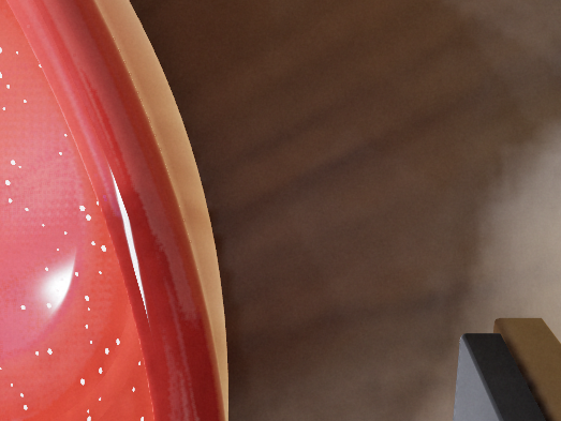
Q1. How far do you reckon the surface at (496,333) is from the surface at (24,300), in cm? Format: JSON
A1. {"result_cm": 9.1}

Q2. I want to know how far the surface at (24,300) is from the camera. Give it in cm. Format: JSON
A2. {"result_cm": 14.8}

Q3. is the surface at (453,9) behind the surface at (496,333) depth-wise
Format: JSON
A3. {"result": true}

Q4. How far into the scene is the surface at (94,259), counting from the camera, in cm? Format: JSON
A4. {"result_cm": 13.9}

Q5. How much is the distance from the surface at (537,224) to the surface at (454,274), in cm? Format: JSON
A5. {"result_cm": 1.2}

